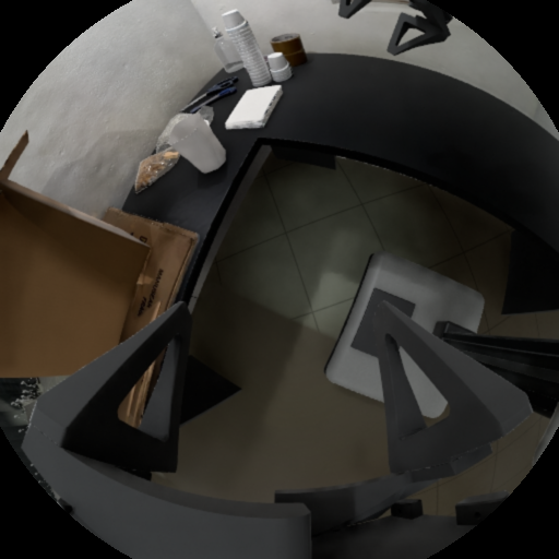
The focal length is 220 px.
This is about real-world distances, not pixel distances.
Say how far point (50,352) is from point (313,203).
My estimate is 104.8 cm.

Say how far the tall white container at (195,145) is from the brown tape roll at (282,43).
My estimate is 40.4 cm.

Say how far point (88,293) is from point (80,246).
My estimate is 8.7 cm.

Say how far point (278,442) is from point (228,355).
My estimate is 48.4 cm.

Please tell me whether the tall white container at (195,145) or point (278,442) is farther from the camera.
Point (278,442) is further away.

